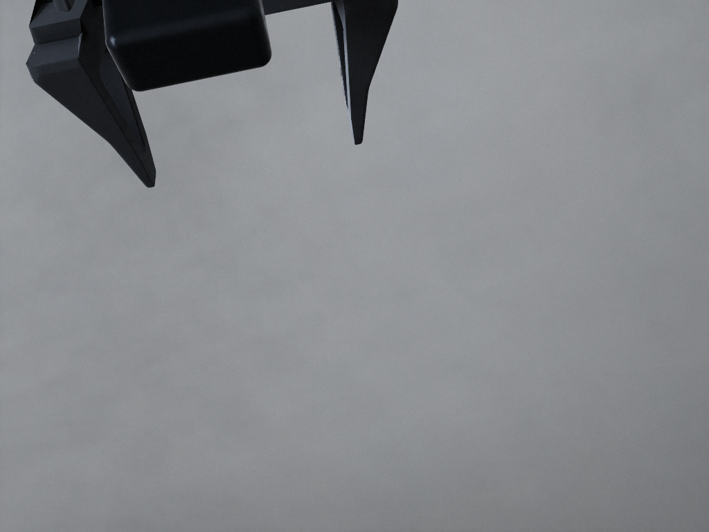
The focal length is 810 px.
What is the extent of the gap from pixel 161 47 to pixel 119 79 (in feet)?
0.459

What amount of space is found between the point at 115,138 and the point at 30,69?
4.4 cm

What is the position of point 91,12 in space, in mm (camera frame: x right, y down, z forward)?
(-103, -99, 318)

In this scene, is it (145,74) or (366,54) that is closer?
(145,74)

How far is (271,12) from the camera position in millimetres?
288

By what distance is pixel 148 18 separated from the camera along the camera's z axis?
21.2 cm

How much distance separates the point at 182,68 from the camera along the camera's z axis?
0.732 ft

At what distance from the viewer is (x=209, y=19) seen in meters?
0.211

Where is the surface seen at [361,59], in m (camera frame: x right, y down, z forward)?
(0.003, -0.079, 0.312)

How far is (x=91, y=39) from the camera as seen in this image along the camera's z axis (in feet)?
1.020

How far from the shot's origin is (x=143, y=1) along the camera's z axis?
0.705ft

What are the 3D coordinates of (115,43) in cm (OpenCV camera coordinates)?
(-6.2, -5.8, 21.1)

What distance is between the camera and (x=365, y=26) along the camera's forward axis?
0.981 feet

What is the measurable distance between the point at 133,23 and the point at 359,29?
108 millimetres

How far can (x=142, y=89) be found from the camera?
22.7 centimetres

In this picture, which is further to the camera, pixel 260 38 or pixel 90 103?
pixel 90 103

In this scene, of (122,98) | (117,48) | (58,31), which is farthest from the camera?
(122,98)

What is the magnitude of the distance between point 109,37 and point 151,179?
14.3 cm

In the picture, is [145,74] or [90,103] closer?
[145,74]

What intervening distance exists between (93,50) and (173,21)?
0.113m

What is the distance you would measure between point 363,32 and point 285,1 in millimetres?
32

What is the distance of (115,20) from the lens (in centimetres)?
21.3

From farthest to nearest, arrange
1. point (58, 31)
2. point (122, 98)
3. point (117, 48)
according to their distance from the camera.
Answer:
point (122, 98), point (58, 31), point (117, 48)
